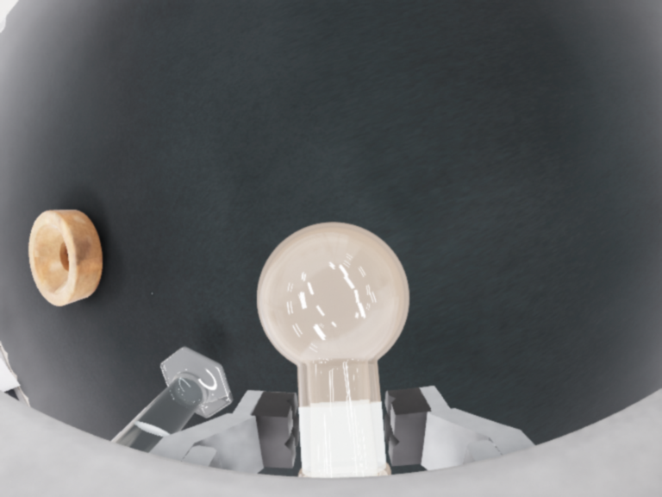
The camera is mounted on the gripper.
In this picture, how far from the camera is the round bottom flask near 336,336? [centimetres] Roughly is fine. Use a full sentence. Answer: The camera is separated from the round bottom flask near 336,336 by 7 centimetres.
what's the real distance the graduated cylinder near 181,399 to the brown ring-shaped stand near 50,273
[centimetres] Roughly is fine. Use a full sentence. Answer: The vector from the graduated cylinder near 181,399 to the brown ring-shaped stand near 50,273 has a length of 16 centimetres.
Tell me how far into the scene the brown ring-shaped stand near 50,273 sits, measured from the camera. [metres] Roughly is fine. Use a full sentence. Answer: The distance between the lens and the brown ring-shaped stand near 50,273 is 0.19 metres.
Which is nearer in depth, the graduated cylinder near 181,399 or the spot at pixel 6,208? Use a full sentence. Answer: Between the spot at pixel 6,208 and the graduated cylinder near 181,399, the nearer to the camera turns out to be the graduated cylinder near 181,399.
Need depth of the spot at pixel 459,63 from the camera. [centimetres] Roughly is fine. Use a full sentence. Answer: In this image, the depth of the spot at pixel 459,63 is roughly 17 centimetres.
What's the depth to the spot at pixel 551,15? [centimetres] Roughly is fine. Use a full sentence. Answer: Measured from the camera, the spot at pixel 551,15 is 16 centimetres away.
